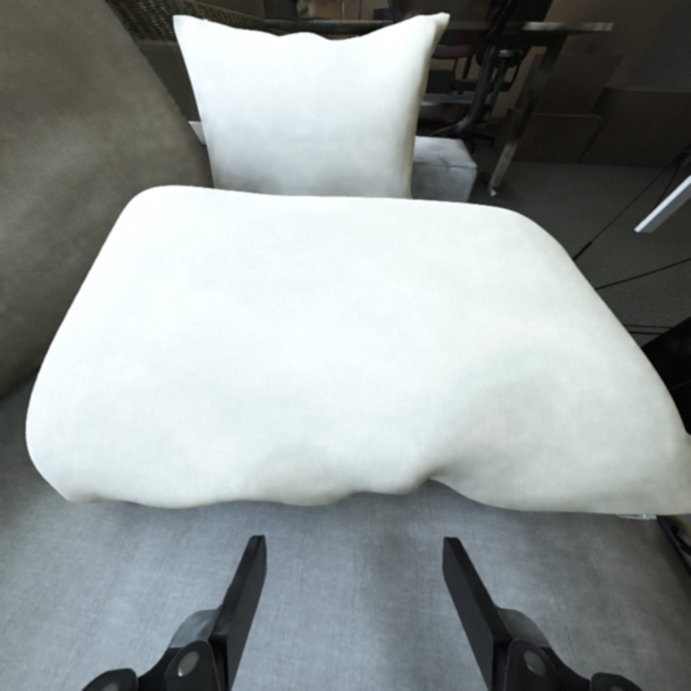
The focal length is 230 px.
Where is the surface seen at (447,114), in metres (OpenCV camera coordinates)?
(0.512, -1.157, 1.166)

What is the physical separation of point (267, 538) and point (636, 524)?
28.7 cm

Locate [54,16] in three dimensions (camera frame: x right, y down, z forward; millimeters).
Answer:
(-376, -425, 300)

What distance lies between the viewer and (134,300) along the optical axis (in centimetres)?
13.4

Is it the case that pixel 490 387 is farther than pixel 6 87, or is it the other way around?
pixel 6 87

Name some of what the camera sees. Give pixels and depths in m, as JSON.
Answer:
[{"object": "white cushion", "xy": [393, 309], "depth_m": 0.134}]

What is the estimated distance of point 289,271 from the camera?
0.475 ft

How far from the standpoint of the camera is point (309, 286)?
14.1cm

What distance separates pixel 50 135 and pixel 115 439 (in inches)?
16.17

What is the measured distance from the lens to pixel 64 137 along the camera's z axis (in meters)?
0.287

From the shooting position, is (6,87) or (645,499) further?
(6,87)

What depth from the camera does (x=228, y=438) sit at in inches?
4.61

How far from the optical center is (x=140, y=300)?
5.26 inches

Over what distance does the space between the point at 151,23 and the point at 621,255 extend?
2.110 meters

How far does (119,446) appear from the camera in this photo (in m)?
0.118

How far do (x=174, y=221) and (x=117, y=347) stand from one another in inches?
3.66

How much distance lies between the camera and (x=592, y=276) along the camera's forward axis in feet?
3.512

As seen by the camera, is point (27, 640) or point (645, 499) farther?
point (27, 640)
